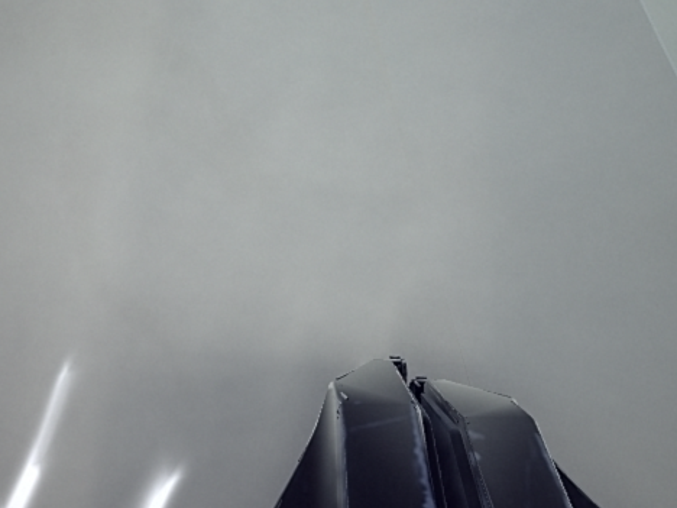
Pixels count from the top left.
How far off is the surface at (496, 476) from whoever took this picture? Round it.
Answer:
Approx. 0.07 meters.
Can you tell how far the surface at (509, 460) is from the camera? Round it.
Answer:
Approx. 0.07 meters.
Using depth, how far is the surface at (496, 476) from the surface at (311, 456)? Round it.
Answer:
Approx. 0.02 meters.
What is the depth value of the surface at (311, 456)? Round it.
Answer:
Approx. 0.08 meters.
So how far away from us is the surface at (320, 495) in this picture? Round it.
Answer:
Approx. 0.08 meters.
